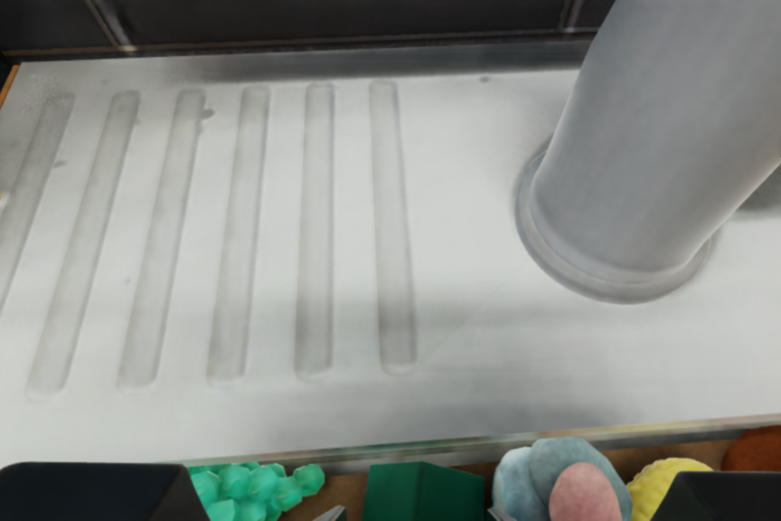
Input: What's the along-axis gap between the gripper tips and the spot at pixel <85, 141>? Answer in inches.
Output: about 1.0 in
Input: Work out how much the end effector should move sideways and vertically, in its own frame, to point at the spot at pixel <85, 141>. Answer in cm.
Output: left: 8.9 cm, up: 11.1 cm
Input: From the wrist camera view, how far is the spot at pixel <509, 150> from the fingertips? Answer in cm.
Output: about 11.4 cm
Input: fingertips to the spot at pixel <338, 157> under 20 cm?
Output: yep
